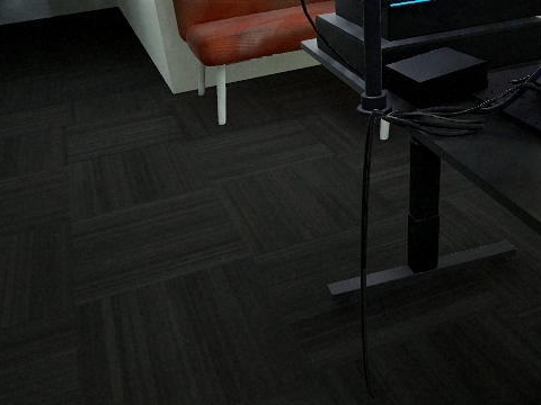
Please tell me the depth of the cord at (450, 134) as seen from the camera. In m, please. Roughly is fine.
Around 0.8 m.
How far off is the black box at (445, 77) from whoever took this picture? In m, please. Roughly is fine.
About 0.9 m.
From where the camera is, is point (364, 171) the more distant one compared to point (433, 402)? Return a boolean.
false
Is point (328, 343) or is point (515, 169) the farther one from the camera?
Point (328, 343), it's more distant.
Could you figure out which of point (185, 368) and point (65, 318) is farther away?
point (65, 318)
